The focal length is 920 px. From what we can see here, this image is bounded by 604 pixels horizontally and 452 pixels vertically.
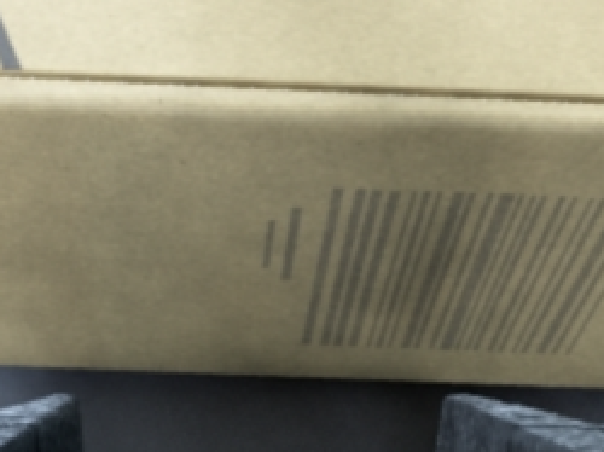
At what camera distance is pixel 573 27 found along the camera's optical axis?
0.157 m

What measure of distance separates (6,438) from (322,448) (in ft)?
0.279

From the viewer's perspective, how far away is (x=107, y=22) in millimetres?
145

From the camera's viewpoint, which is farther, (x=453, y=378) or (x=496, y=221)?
(x=453, y=378)

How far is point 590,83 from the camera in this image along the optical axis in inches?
5.79

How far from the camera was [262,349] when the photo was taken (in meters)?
0.179

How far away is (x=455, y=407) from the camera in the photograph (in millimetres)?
139

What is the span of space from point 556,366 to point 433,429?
27 mm

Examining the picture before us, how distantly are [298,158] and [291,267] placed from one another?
2.5 centimetres

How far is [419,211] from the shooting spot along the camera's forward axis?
15.3cm

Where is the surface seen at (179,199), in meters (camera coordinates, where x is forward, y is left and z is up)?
(0.148, 0.020, 0.004)

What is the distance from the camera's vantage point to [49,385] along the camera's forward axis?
179mm

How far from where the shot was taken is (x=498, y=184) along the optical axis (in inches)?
5.92

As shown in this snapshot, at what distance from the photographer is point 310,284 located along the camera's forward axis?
165 mm

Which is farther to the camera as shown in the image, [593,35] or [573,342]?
[573,342]

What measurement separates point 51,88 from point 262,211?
0.128 ft

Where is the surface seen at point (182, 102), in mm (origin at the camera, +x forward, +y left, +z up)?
(135, 17, 18)

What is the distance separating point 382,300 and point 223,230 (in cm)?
3.4

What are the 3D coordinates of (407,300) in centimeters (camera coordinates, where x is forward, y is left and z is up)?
(17.0, -1.9, -1.4)

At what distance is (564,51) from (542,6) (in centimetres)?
1.2
